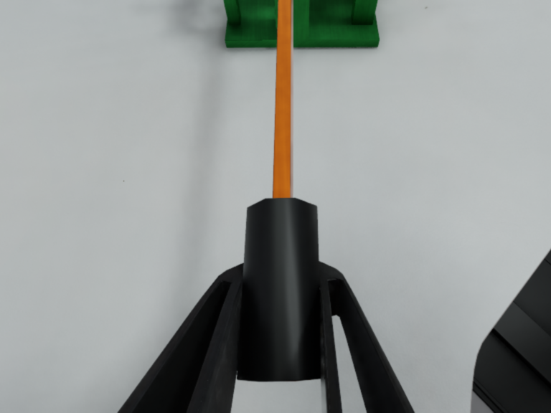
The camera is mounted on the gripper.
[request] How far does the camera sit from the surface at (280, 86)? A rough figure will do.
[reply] It's roughly 11cm from the lens.
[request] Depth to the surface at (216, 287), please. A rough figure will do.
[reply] It's roughly 9cm from the lens.
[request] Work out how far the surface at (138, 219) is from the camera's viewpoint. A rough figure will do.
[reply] I'd say 23cm.
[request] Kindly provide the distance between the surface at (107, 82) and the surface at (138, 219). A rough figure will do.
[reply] I get 13cm.
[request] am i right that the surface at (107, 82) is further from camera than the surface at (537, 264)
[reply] yes
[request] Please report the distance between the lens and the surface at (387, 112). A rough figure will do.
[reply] Its depth is about 25cm.
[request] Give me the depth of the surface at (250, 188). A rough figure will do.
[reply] 23cm or so.
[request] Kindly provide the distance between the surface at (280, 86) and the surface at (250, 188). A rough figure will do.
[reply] Best guess: 12cm.
